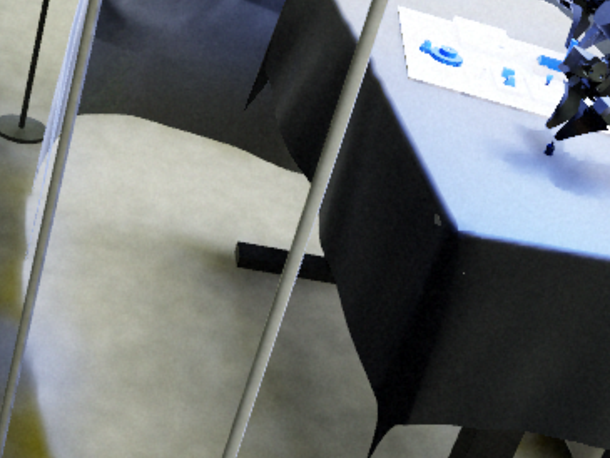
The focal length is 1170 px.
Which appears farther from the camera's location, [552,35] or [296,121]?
[552,35]

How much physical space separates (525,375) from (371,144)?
18.04 inches

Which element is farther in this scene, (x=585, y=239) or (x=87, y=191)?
(x=87, y=191)

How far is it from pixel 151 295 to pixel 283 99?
0.520 metres

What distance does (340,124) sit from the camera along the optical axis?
45.79 inches

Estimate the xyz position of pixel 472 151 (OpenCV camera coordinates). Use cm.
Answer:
(25.2, -11.7, 176.6)

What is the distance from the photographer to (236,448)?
1.361 metres

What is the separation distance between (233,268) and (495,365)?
1.204m

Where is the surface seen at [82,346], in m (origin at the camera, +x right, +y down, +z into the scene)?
(-0.438, 0.232, 2.324)

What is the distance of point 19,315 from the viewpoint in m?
2.353

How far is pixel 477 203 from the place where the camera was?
63.30 inches

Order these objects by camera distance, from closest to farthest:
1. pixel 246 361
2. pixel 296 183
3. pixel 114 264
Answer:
1. pixel 246 361
2. pixel 114 264
3. pixel 296 183

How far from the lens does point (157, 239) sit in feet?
9.041

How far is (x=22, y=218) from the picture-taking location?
266.8cm

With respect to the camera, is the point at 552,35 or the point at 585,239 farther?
the point at 552,35

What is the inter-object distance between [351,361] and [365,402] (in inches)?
5.30

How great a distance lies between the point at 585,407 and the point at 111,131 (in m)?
1.827

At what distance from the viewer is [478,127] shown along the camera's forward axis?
1859mm

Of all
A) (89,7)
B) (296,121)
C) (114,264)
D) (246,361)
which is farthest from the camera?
(114,264)

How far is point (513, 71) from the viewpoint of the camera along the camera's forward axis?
205.9 centimetres

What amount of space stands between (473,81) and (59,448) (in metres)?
0.963

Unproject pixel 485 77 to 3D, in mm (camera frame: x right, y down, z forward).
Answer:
(317, -266, 2057)

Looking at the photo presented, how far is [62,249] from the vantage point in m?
2.602
